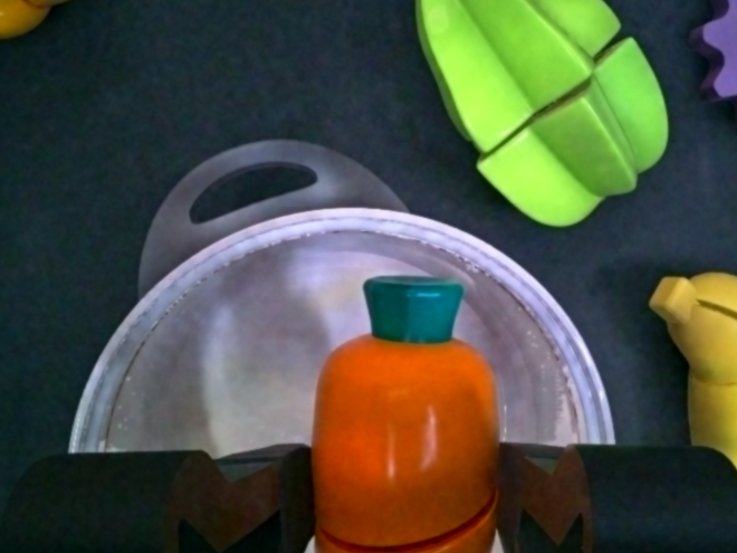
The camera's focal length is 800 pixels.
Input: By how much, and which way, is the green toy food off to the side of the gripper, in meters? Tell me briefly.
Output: Something like 0.02 meters right.
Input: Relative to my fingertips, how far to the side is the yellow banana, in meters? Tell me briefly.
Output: Best guess: 0.09 meters right.
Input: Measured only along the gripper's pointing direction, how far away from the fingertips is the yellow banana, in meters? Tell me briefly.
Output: Around 0.03 meters to go.
